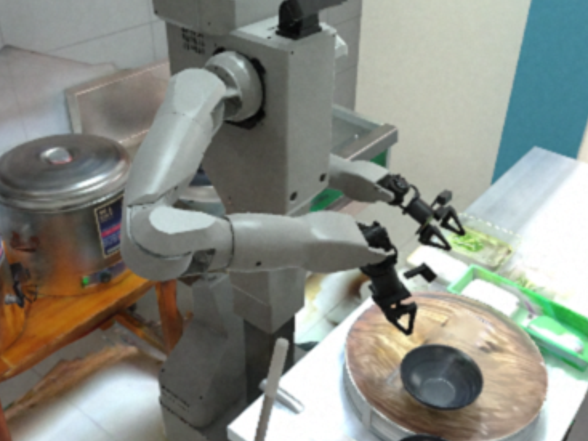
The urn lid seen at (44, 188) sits 1.87 m from the camera.
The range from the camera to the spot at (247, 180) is 1.58 m.
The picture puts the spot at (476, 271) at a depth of 1.79 m.
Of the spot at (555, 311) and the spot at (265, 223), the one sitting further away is the spot at (555, 311).
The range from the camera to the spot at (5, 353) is 1.86 m.
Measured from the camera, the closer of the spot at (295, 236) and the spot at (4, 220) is the spot at (295, 236).
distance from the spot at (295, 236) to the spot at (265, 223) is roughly 0.06 m
